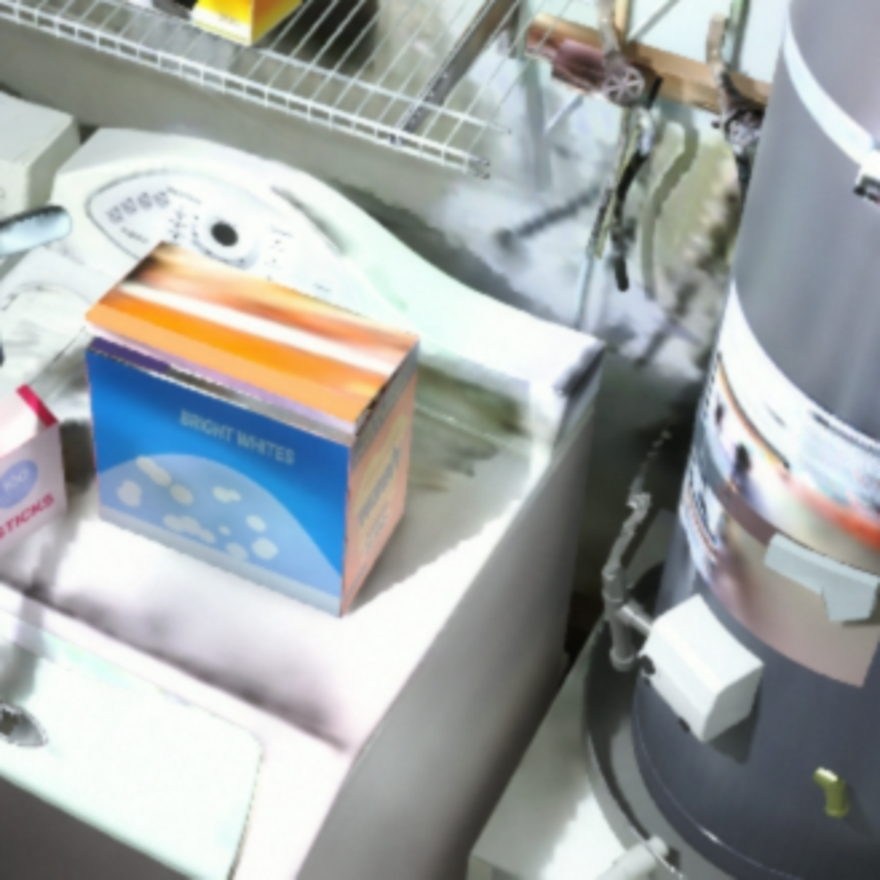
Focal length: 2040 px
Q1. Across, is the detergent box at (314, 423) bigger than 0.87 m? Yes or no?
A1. No.

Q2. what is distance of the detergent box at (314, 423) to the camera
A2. 2.03 m.

